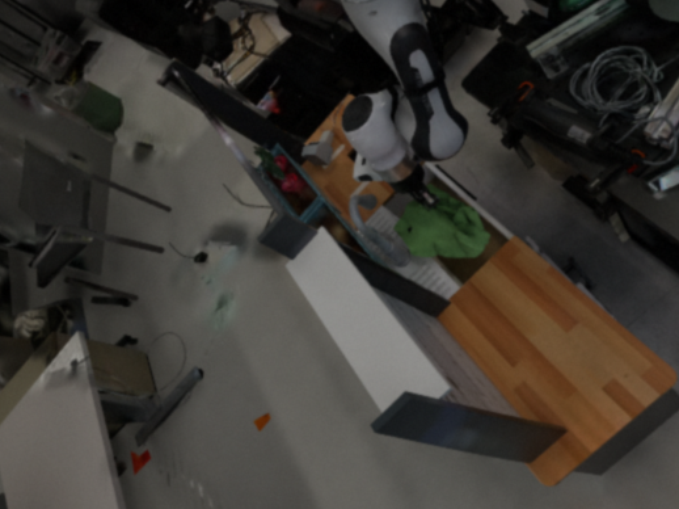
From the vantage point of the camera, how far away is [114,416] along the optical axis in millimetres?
2307

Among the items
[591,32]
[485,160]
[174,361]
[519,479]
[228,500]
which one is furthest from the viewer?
[174,361]

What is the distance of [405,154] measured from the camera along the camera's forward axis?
102.2cm

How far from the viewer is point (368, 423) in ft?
6.215

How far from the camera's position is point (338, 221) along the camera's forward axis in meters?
1.289

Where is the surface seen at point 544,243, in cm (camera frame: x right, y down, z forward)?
(64.1, -3.7, 174.1)

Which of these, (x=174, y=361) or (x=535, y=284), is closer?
(x=535, y=284)

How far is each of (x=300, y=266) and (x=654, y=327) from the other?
43.86 inches

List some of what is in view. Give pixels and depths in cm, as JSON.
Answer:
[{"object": "green towel", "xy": [469, 235], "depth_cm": 118.5}, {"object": "coiled grey cable", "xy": [636, 72], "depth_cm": 96.1}, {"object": "grey faucet", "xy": [386, 244], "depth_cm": 124.9}]

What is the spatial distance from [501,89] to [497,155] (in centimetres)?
80.6

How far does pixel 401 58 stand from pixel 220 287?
1.945m

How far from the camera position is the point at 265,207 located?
2.568 meters

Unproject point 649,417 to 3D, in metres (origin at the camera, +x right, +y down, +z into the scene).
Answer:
(0.700, 0.368, 1.285)

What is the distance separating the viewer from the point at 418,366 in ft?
2.272

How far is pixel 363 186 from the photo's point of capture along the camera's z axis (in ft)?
4.840

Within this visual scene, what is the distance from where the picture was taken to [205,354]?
248.2 cm

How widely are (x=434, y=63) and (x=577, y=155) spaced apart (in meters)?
0.372

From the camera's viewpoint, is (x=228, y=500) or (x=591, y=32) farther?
(x=228, y=500)
